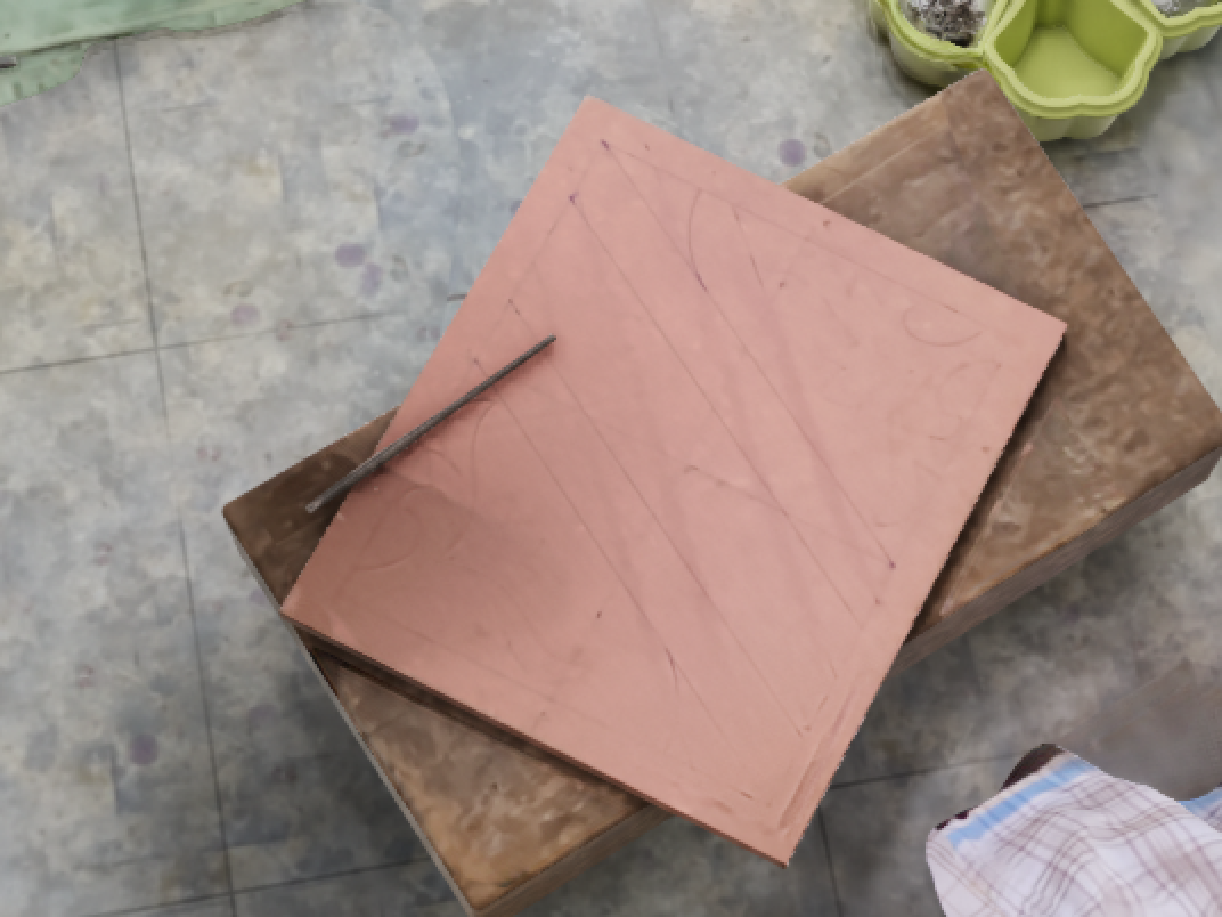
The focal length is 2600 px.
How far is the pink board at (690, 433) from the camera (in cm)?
135.3
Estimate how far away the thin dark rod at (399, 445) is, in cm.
129.6
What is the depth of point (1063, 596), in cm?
143.5
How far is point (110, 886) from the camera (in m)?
1.36
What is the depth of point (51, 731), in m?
1.38
